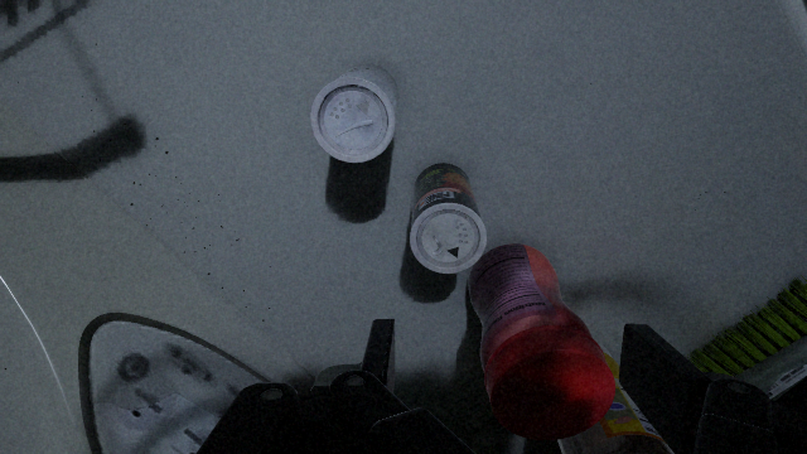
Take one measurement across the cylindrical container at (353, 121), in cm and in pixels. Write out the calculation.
Physical size ≈ 2.9 cm
Endpoints: (353, 90), (353, 150)
Apparent size = 150 − 90 = 60 px
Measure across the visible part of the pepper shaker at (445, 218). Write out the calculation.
Physical size ≈ 3.8 cm
Endpoints: (412, 218), (481, 218)
Apparent size = 481 − 412 = 69 px
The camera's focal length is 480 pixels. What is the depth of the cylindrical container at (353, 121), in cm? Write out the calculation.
Distance from the camera = focal length × physical size / apparent size = 480 × 2.9 / 60 = 23.2 cm
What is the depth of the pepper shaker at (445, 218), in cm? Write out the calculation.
Distance from the camera = focal length × physical size / apparent size = 480 × 3.8 / 69 = 26.4 cm
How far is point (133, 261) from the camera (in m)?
0.346
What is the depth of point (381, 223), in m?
0.354
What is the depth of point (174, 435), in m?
0.327
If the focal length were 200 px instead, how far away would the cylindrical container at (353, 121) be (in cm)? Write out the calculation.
Distance from the camera = focal length × physical size / apparent size = 200 × 2.9 / 60 = 9.7 cm
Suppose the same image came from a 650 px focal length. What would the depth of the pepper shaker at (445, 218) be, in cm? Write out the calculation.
Distance from the camera = focal length × physical size / apparent size = 650 × 3.8 / 69 = 35.8 cm
